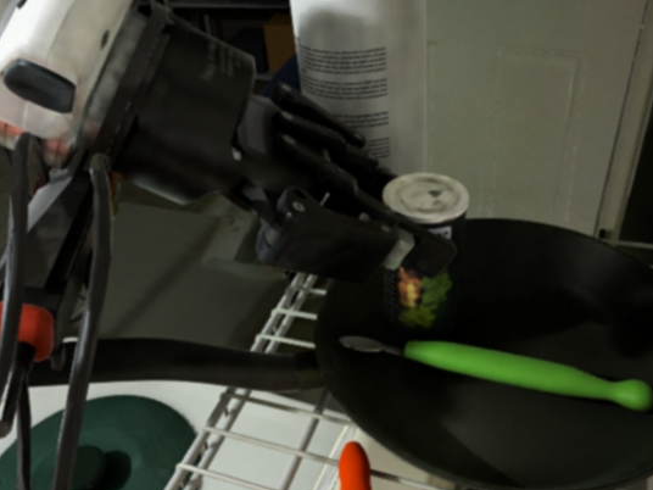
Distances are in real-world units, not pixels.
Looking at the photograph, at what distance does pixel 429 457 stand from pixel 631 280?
163 mm

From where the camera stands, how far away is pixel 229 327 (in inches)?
84.70

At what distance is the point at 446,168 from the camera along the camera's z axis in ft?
5.879

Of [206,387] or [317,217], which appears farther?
[206,387]

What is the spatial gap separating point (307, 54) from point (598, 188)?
142.5cm

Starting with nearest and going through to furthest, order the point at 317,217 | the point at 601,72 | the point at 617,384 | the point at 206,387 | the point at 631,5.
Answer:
the point at 317,217
the point at 617,384
the point at 206,387
the point at 631,5
the point at 601,72

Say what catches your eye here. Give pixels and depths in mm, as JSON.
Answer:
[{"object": "green utensil", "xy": [619, 393], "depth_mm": 315}]

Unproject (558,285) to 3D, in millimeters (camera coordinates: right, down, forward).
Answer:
(147, 26, 399)

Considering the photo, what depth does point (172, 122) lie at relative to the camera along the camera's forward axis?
24.5 cm

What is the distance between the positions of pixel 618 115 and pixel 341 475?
141.3cm

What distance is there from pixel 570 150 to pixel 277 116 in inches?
56.87

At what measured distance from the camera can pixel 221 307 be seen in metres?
2.235

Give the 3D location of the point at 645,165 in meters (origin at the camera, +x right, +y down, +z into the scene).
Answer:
(0.384, -0.096, 0.758)

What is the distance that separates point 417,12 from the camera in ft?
1.142

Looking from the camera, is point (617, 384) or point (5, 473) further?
point (5, 473)

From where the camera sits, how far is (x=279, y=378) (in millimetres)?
329

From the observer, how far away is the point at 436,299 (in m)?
0.335

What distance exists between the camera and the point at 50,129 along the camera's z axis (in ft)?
0.749
